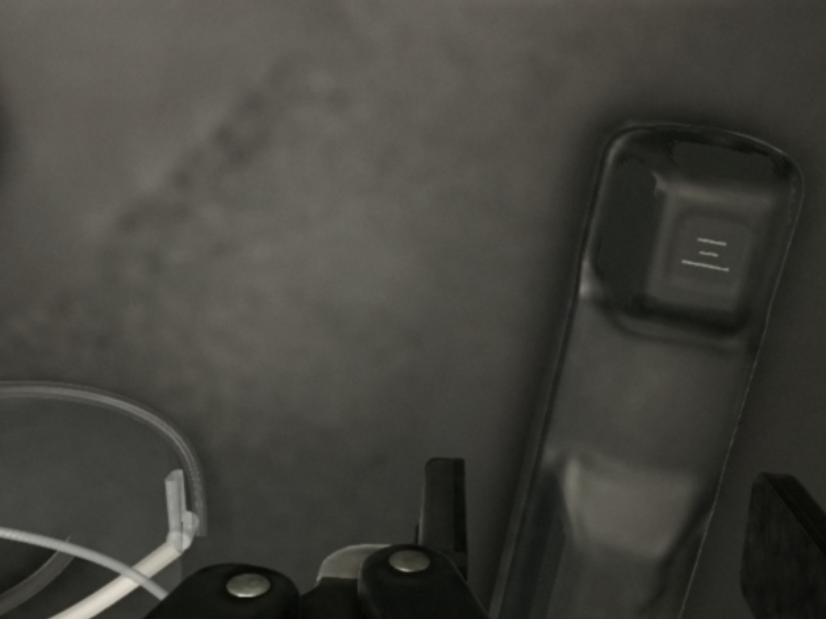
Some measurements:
How much space is there between your fingertips and the dark grey bar in cm? Just the number.
7.1
Which way should I jog the tool to line it up with the clear safety glasses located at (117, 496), left or right?
left
How big is the gap between the gripper tips and point (63, 26) in cm? Just the number.
16.4
Quick sanity check: is point (793, 36) closer than 8 centimetres to the end effector tips? (yes/no)
No.
tcp to the clear safety glasses along the approach axis, how far
(Unit: cm) Just the number.
6.2
